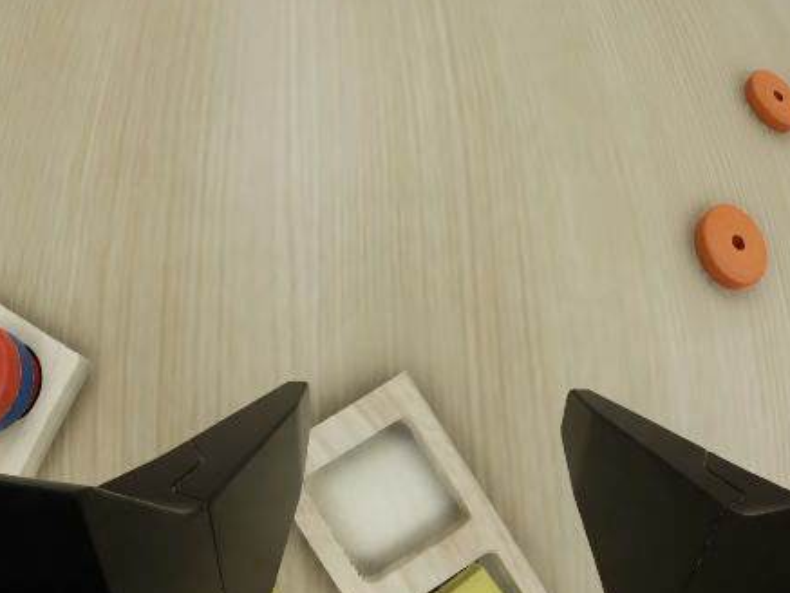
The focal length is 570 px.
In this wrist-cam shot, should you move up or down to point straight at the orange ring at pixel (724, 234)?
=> up
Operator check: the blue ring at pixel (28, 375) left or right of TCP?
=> left
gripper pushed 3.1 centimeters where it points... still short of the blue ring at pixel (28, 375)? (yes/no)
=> yes
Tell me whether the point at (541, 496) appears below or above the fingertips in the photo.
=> below
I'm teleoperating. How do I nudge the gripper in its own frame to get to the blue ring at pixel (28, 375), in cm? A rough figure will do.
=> 13 left, then 2 down, then 5 forward
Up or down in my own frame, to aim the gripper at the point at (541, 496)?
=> down
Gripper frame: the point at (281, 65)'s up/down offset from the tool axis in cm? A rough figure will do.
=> 8 up
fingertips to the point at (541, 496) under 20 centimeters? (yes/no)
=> yes
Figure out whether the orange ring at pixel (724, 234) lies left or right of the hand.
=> right
